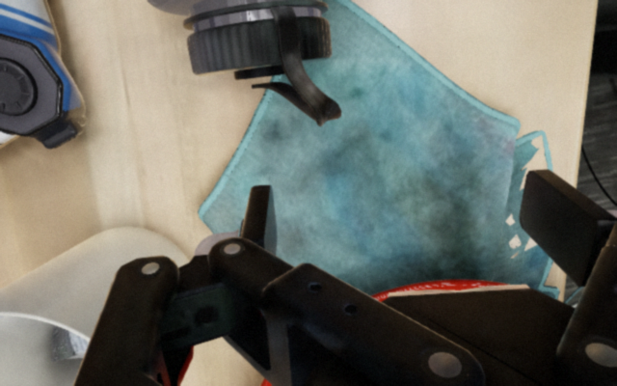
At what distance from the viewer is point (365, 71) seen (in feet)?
0.815

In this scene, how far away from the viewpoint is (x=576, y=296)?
4.423 ft

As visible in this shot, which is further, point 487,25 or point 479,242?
point 479,242

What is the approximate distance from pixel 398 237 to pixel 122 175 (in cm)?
16.7

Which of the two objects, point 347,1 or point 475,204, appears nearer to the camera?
point 347,1

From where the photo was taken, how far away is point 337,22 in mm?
242

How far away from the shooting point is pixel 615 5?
1158mm

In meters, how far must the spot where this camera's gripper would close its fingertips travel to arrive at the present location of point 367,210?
0.098

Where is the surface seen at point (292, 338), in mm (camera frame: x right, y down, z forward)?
(-3, 29, 90)

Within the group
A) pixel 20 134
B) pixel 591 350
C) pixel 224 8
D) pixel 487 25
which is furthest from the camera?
pixel 487 25

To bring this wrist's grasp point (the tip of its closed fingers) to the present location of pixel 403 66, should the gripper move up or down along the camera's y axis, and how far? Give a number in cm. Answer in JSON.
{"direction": "up", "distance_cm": 6.7}

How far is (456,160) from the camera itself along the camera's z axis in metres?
0.257

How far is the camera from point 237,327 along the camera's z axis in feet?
0.367

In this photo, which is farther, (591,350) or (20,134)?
(20,134)

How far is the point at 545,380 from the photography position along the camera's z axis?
7.2 centimetres

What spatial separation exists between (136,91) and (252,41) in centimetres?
10.8

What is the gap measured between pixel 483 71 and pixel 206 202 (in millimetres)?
172

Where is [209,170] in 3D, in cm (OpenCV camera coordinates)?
(-5.8, -1.3, 26.3)

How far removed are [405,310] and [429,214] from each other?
18.3 cm

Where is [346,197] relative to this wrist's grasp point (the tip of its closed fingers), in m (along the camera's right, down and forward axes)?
(-0.008, 0.006, 0.094)

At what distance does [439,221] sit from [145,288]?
20.4 cm

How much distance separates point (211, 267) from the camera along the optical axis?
10.6 cm

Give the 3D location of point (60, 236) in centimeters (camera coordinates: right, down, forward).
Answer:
(-15.1, 2.7, 27.3)

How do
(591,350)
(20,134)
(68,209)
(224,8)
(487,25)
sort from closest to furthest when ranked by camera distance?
(591,350) < (224,8) < (20,134) < (487,25) < (68,209)

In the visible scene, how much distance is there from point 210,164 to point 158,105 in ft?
0.143

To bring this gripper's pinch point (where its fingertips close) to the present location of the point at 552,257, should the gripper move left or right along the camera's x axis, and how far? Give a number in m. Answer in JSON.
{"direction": "right", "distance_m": 0.045}

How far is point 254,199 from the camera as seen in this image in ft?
0.452
